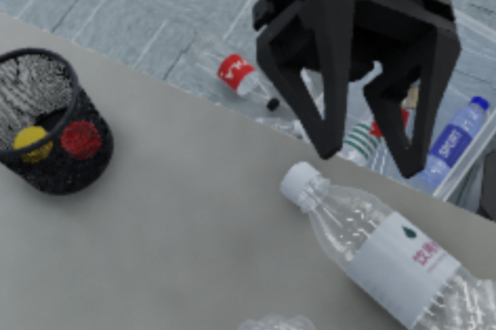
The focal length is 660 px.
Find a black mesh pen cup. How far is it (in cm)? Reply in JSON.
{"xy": [53, 122], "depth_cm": 59.7}
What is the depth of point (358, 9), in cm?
34.4
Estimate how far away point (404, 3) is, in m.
0.360
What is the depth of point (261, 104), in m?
1.441
